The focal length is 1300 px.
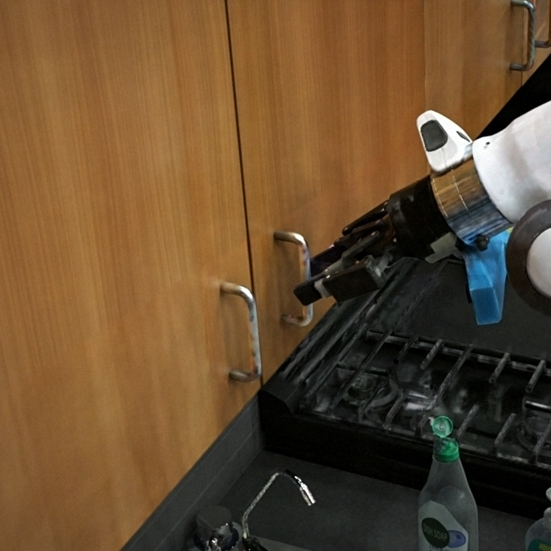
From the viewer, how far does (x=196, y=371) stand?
1.182 m

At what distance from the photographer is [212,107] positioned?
3.694ft

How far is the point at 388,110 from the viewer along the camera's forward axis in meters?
1.491

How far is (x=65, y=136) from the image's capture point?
0.942 meters

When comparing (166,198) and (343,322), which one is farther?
(343,322)

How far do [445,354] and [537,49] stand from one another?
1.700 feet

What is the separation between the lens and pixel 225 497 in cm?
195.8

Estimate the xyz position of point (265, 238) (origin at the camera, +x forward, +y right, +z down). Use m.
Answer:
(1.260, -0.010, -0.036)

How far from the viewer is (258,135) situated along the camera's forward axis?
1212 mm

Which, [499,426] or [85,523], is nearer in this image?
[85,523]

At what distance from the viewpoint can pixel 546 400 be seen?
6.642 feet

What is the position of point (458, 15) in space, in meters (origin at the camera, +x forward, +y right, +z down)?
(1.649, 0.232, -0.330)

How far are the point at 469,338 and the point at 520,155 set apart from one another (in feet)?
3.306

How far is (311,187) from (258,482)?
76.7cm

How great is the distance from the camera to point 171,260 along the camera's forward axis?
1108 millimetres

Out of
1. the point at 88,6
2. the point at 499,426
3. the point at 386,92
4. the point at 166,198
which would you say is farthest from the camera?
the point at 499,426

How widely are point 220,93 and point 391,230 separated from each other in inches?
8.59
